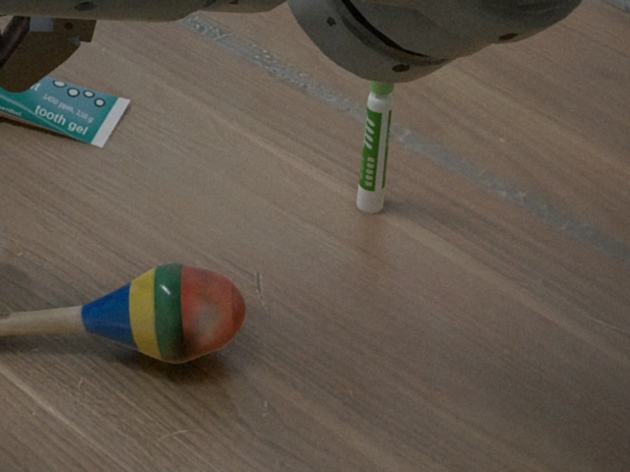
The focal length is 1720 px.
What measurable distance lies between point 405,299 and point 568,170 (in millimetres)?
192

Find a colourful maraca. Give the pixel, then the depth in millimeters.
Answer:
[177,315], 1005 millimeters

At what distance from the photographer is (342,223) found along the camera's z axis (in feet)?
3.80

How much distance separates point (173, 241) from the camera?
3.722ft

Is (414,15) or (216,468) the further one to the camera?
(216,468)

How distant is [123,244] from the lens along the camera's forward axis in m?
1.13

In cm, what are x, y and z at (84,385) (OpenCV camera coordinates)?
(-13.7, 8.9, 102.4)

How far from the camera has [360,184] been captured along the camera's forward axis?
1160 millimetres

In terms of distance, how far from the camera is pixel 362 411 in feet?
3.35

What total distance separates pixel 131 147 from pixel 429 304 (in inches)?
10.08

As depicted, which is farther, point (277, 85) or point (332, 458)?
point (277, 85)

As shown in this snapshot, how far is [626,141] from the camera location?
1254mm

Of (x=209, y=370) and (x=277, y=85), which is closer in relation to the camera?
(x=209, y=370)

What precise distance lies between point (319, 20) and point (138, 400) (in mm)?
451

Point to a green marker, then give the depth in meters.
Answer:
(371, 171), 1.148 meters

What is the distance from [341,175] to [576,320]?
206 mm

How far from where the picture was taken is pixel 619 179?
1.22m

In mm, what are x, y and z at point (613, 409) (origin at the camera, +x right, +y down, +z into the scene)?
(180, 104, 1034)

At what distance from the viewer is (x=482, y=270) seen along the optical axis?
1.13 m
